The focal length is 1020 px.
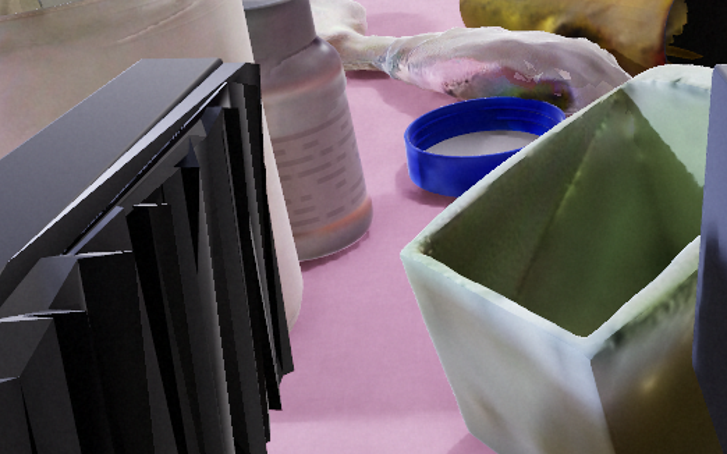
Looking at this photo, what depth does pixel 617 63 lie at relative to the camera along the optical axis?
1.541 ft

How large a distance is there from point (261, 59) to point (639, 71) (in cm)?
19.1

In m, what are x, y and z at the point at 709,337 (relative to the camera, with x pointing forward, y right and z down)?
(0.079, 0.028, 0.009)

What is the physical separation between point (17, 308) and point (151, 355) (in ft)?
0.041

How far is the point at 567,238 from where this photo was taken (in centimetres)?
26.8

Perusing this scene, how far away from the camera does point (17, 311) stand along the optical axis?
45 millimetres

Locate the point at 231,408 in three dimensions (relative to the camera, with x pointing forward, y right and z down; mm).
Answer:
(74, -9, 13)

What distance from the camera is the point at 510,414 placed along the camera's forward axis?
24.7cm

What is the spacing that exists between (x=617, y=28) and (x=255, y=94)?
0.406 metres

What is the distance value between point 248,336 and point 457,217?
0.587 feet

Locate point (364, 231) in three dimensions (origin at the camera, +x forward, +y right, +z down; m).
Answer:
(0.393, 0.001, 0.002)

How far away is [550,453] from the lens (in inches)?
9.43

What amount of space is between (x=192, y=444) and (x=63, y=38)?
0.732ft

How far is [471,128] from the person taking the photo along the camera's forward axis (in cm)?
46.5

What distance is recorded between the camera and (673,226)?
27.9cm

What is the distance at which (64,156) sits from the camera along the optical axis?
61mm

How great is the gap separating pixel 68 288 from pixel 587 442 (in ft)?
0.614

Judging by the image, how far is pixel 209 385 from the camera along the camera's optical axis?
6.6 cm
